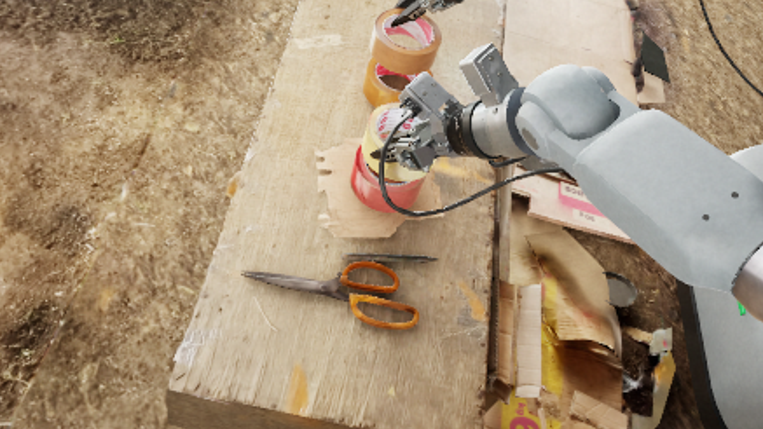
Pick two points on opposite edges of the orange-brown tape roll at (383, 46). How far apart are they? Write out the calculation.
True size: about 10.1 cm
Edges: (372, 34), (437, 50)
Size in the image = sqrt((437 - 372)^2 + (50 - 34)^2) = 67 px
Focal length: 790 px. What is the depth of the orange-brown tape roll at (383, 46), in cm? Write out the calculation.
Depth = focal length * true size / size in the image = 790 * 10.1 / 67 = 119.1 cm
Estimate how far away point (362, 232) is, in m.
1.065
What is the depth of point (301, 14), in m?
1.336
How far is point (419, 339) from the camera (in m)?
0.984
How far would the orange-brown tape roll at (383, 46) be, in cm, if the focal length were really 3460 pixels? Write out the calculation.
Depth = focal length * true size / size in the image = 3460 * 10.1 / 67 = 521.6 cm
